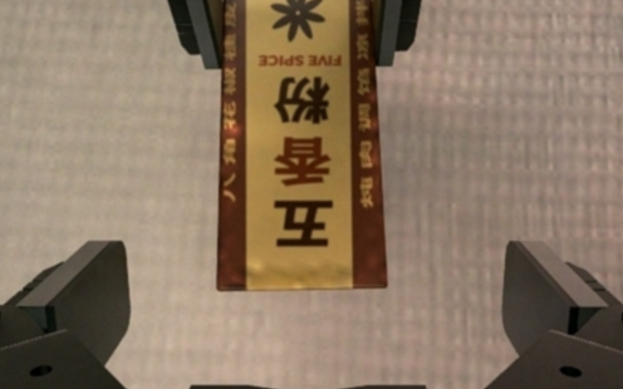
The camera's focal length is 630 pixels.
**Camera distance of pixel [335, 250]?**
The depth is 207 millimetres.

**Camera distance of pixel [303, 270]?**
The depth is 207 millimetres.

**Camera distance of pixel [264, 47]?**
The depth is 218 millimetres.

**Camera distance of pixel [235, 10]?**
The depth is 220 millimetres.

**Camera distance of pixel [222, 245]?**
The depth is 208 millimetres.

